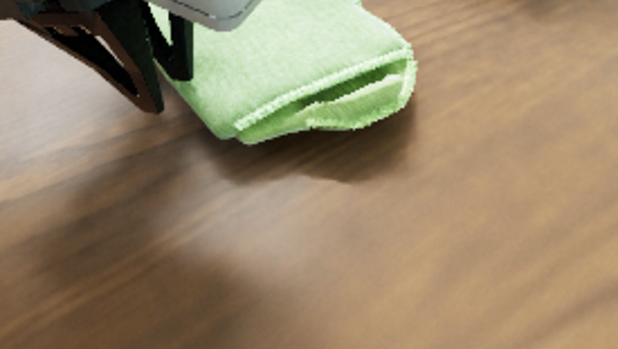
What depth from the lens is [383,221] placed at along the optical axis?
0.258 meters

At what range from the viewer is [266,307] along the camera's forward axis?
0.724 feet

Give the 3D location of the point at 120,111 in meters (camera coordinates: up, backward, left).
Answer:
(0.038, -0.256, 0.114)

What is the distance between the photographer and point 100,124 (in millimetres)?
248

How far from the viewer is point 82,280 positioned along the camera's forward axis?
205 mm

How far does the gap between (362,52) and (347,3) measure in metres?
0.051

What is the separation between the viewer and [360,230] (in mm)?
252

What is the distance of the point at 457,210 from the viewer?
272 mm

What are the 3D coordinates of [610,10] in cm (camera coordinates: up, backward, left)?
(14.1, -41.3, -24.2)

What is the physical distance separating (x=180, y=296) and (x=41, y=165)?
103mm

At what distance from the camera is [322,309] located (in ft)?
0.744

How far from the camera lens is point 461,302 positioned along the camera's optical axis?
0.804ft

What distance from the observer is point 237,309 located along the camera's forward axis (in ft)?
0.712

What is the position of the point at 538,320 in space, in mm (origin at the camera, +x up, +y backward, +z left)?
(-63, -250, -100)

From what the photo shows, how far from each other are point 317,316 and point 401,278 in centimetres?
4.6
